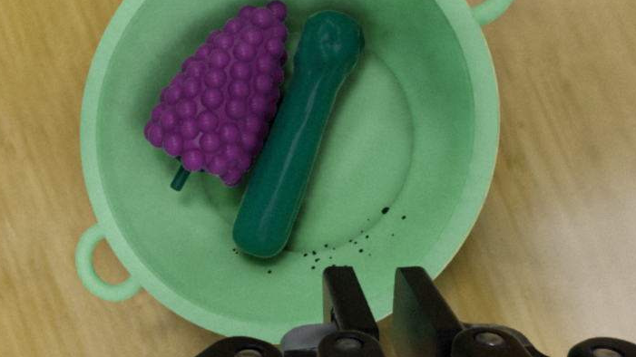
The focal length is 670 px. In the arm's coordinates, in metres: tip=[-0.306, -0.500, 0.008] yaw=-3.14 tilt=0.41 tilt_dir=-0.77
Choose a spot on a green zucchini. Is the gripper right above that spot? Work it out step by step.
Green zucchini: pixel (322, 62)
Where the gripper would land: (400, 265)
Error right in the image ≈ -0.030 m
Error up in the image ≈ 0.080 m
Image right, in the arm's axes = (cos(yaw), sin(yaw)) = (cos(-3.14), sin(-3.14)) = (-1.000, -0.002)
Image up, in the arm's axes = (-sin(yaw), cos(yaw)) = (0.002, -1.000)
Move = error right × image right + error up × image up = -0.030 × (-1.000, -0.002) + 0.080 × (0.002, -1.000) = (0.030, -0.080) m
New position = tip + move = (-0.306, -0.500) + (0.030, -0.080) = (-0.276, -0.580) m
Distance to move = √(0.030² + (-0.080)²) = 0.085 m
Lined up (within 0.02 m)? 0.085 ≥ 0.02, so no
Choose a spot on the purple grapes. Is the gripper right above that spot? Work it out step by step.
Purple grapes: pixel (234, 89)
Where the gripper would land: (400, 265)
Error right in the image ≈ -0.064 m
Error up in the image ≈ 0.071 m
Image right, in the arm's axes = (cos(yaw), sin(yaw)) = (cos(-3.14), sin(-3.14)) = (-1.000, -0.002)
Image up, in the arm's axes = (-sin(yaw), cos(yaw)) = (0.002, -1.000)
Move = error right × image right + error up × image up = -0.064 × (-1.000, -0.002) + 0.071 × (0.002, -1.000) = (0.064, -0.071) m
New position = tip + move = (-0.306, -0.500) + (0.064, -0.071) = (-0.242, -0.571) m
Distance to move = √(0.064² + (-0.071)²) = 0.096 m
Lined up (within 0.02 m)? 0.096 ≥ 0.02, so no
